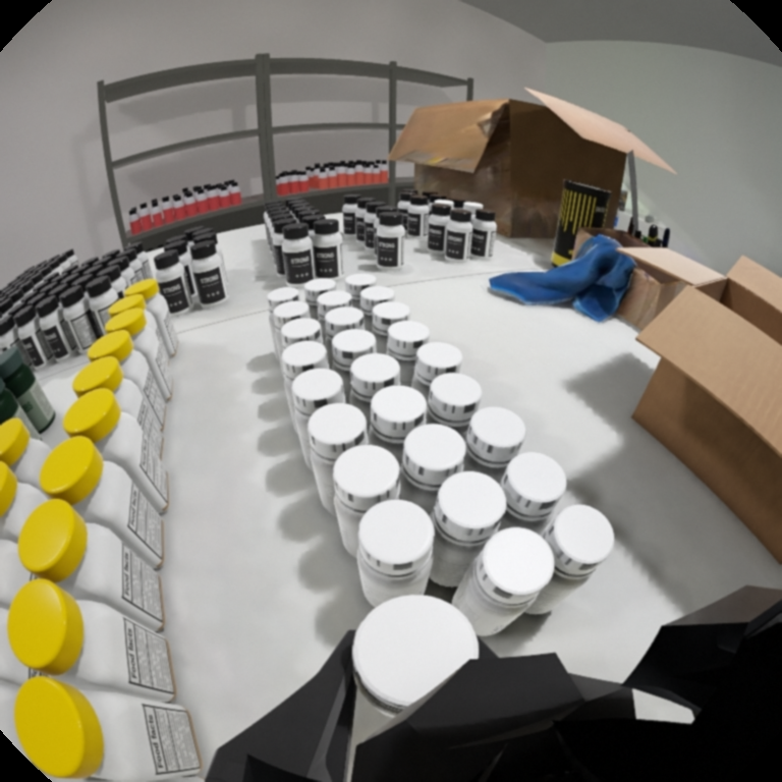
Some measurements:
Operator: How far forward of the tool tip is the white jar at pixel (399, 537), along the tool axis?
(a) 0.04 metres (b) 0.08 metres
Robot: a
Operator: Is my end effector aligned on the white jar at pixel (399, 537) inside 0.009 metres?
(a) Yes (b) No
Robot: b
